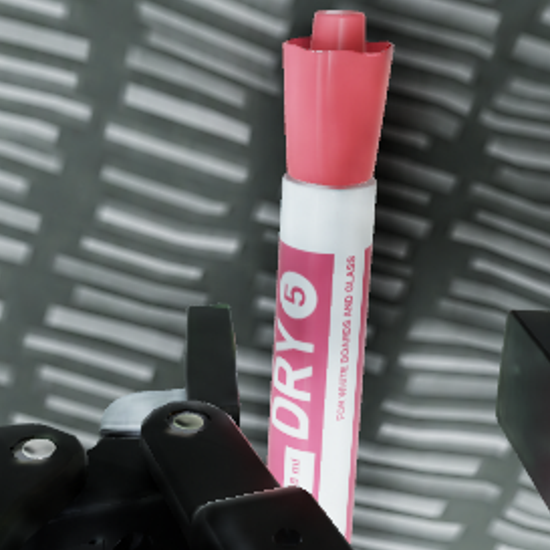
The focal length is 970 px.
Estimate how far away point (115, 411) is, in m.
0.135
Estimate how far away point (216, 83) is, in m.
0.176
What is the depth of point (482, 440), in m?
0.202
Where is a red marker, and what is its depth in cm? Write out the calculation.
Pixel: (333, 234)
Endpoints: (274, 354), (364, 360)
Span in the image = √((364 - 274)² + (360 - 354)²) = 90 px
Actual span ≈ 1.7 cm
Depth = focal length · actual span / span in the image = 970 · 1.7 / 90 = 18.3 cm
